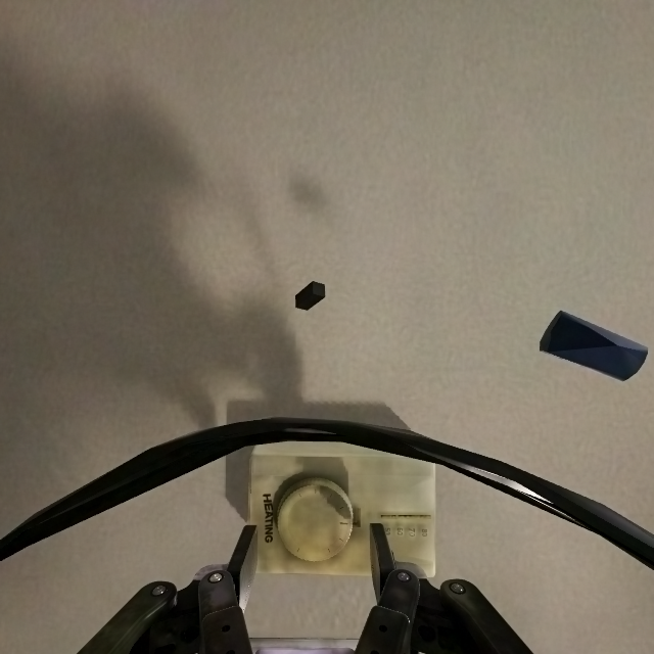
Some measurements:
In the left-right direction, the point at <638, 437> is displaced from the claw by 23 centimetres right.
Relative to where the gripper currently aims, the point at <398, 174> lies 6 centimetres right and 23 centimetres up.
On the wrist cam picture, the point at <638, 437> is away from where the fingers aim, vertically, by 4 centimetres up.
Only counting the approach direction, the point at <228, 271> is forward of the fingertip plane by 6 centimetres.
The thermostat dial lies roughly 2 centimetres from the fingertips.
